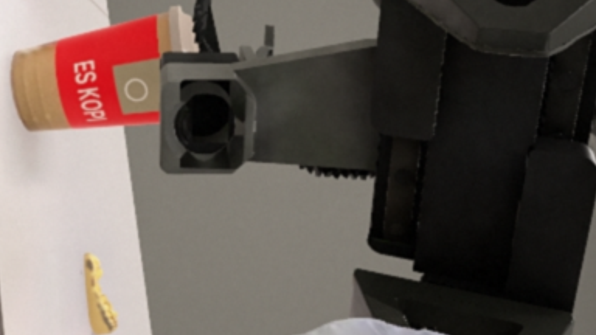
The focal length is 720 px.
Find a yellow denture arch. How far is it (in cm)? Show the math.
Location: (97, 306)
Endpoints: (95, 255), (105, 334)
Size in pixels = sqrt((105 - 95)^2 + (334 - 255)^2) = 80 px
Physical size ≈ 6.6 cm
Distance from the camera = focal length * physical size / size in pixels = 720 * 6.6 / 80 = 59.4 cm
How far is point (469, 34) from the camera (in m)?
0.147
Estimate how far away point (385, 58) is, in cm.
22.5
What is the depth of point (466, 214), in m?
0.235
